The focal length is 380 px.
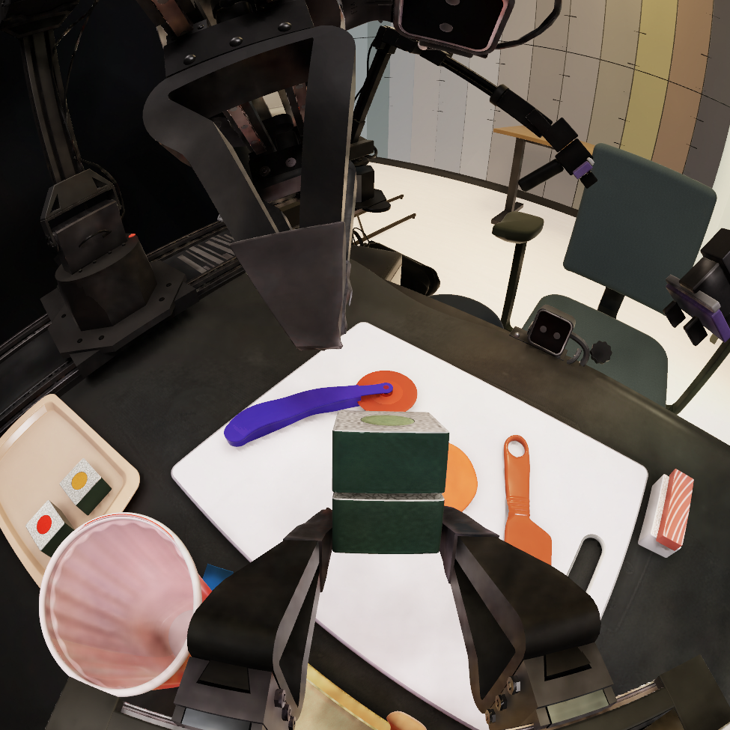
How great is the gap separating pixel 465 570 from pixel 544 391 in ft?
1.046

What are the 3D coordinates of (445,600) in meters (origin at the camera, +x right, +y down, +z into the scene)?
(0.055, 0.164, 0.226)

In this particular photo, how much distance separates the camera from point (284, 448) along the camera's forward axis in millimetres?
321

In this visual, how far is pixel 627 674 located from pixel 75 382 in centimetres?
63.4

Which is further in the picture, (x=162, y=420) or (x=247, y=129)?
(x=162, y=420)

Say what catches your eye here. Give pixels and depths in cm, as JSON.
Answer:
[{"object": "orange knife", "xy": [523, 539], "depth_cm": 25.2}, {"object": "toy rice block", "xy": [657, 506], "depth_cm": 24.6}, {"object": "toy salmon slice", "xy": [680, 481], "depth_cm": 24.9}, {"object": "sushi slice", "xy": [96, 490], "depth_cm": 26.1}, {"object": "green block", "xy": [410, 445], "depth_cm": 11.4}, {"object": "utensil", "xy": [248, 422], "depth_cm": 32.3}]

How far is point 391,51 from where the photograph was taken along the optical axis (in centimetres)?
49.8

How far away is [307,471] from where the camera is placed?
1.000 feet

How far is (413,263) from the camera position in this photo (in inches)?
69.42

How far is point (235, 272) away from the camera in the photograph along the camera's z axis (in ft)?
1.809

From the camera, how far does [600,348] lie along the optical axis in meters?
0.388

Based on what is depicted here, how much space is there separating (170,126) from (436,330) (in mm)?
401

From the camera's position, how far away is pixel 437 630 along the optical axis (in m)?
0.210

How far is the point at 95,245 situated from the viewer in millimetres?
370

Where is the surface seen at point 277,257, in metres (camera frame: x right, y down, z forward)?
(-0.020, -0.025, 0.084)

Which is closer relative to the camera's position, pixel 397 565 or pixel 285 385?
pixel 397 565

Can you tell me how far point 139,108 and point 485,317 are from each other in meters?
0.899

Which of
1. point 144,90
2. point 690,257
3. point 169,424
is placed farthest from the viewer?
point 690,257
